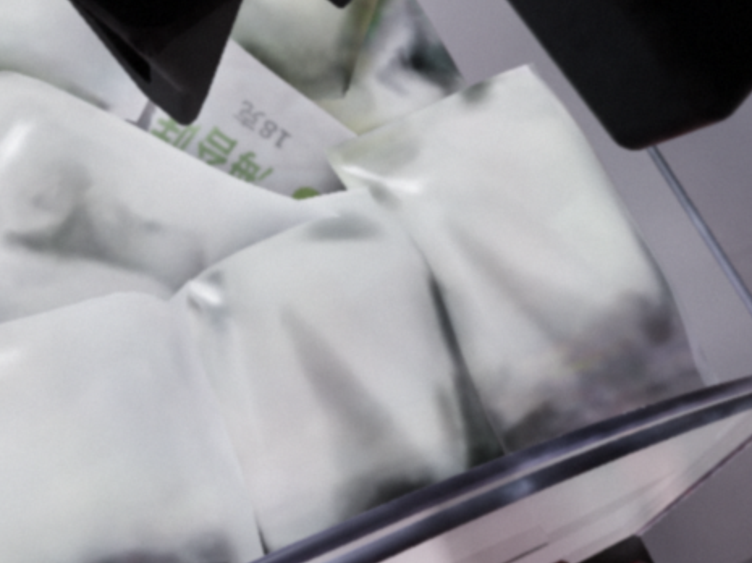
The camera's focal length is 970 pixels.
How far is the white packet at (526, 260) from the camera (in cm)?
29.0
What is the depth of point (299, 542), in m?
0.14
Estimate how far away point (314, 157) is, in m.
0.30
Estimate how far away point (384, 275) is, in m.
0.26
